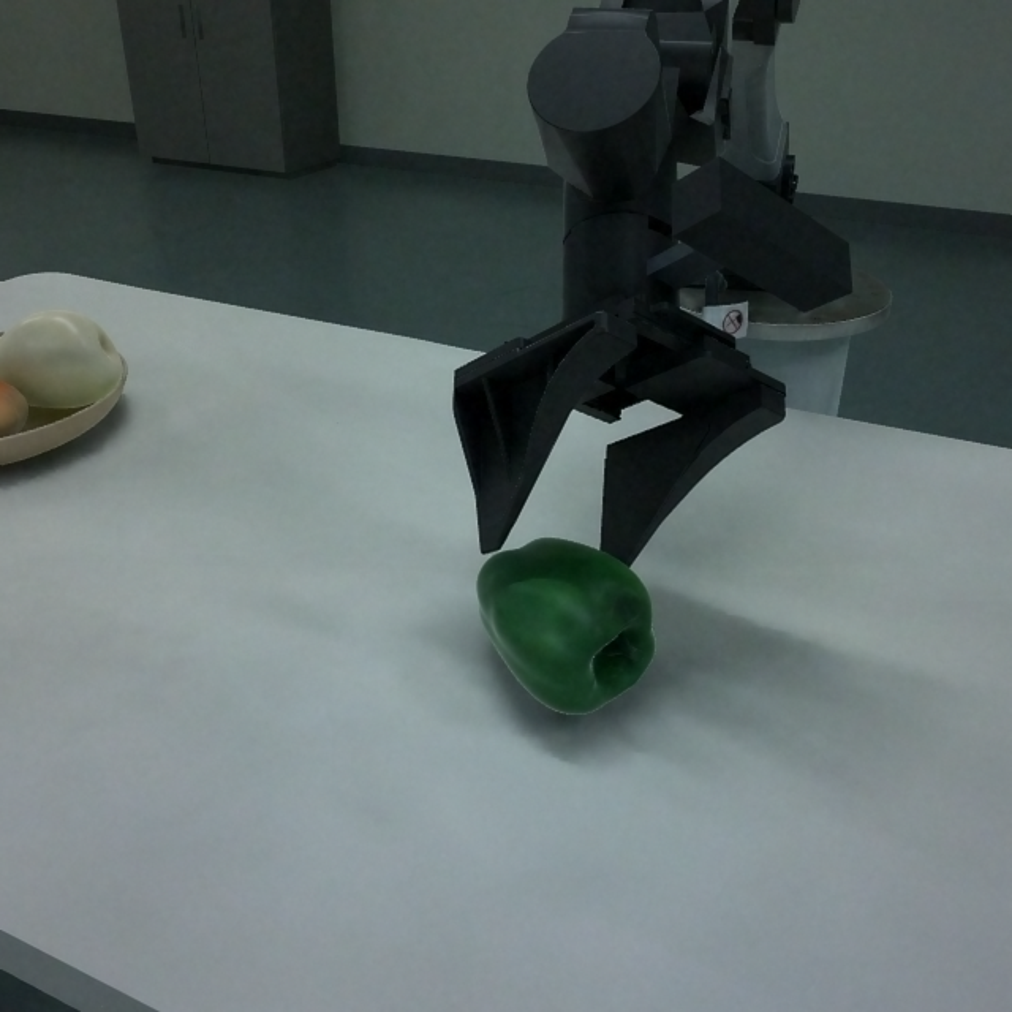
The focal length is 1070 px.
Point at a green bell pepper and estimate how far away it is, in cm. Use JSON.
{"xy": [562, 611], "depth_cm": 45.7}
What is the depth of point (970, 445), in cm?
74.4
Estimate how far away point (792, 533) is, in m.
0.634
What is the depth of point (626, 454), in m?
0.547
